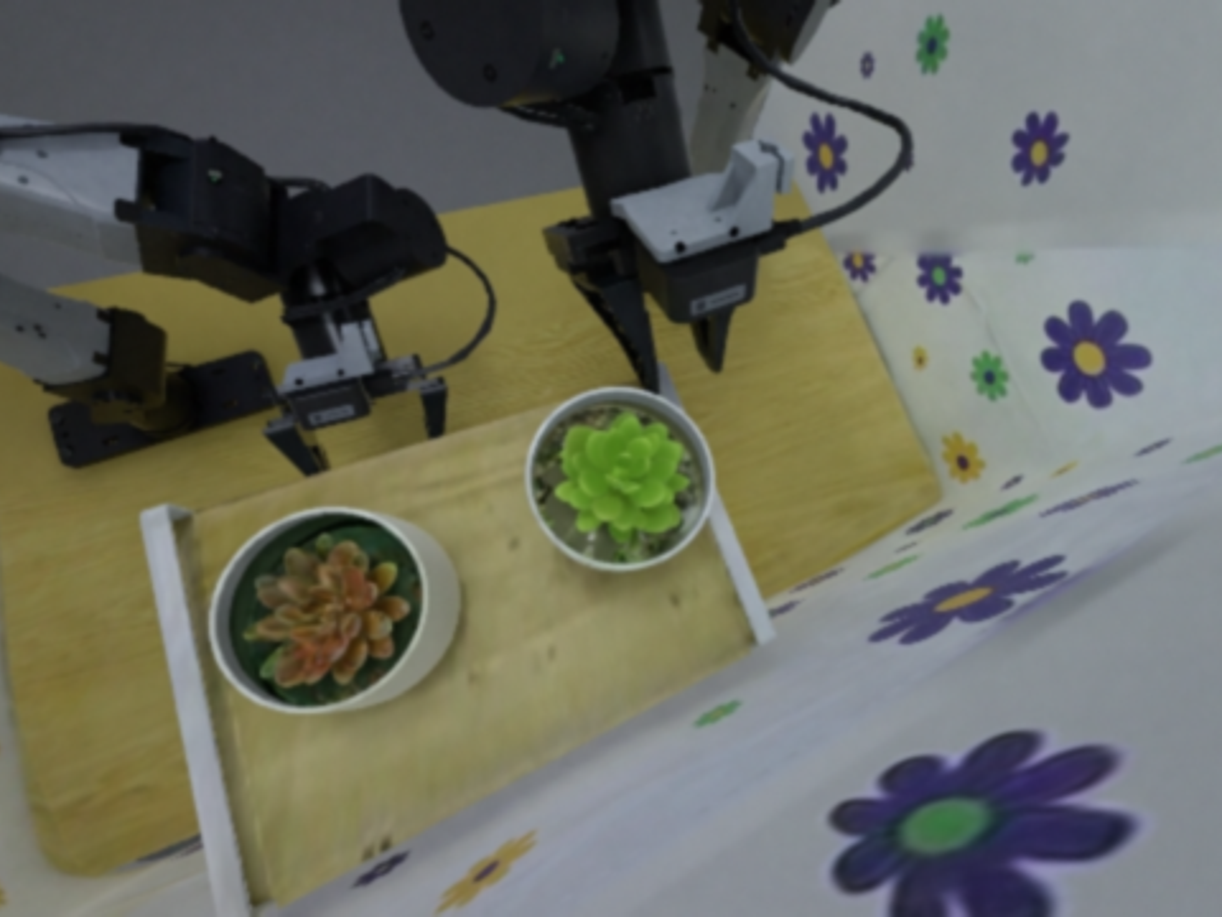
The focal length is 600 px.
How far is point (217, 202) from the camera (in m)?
0.364
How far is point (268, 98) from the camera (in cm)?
156.6
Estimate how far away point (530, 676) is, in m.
0.340
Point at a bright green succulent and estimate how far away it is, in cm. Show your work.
Pixel: (658, 482)
Edges: (553, 412), (685, 544)
Apparent size = √((685 − 553)² + (544 − 412)²) = 187 px
Real size ≈ 9.3 cm
Depth = focal length × real size / apparent size = 600 × 9.3 / 187 = 29.8 cm
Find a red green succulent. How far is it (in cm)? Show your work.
Pixel: (370, 638)
Edges: (334, 507), (334, 710)
Apparent size = 710 − 507 = 203 px
Real size ≈ 9.3 cm
Depth = focal length × real size / apparent size = 600 × 9.3 / 203 = 27.5 cm
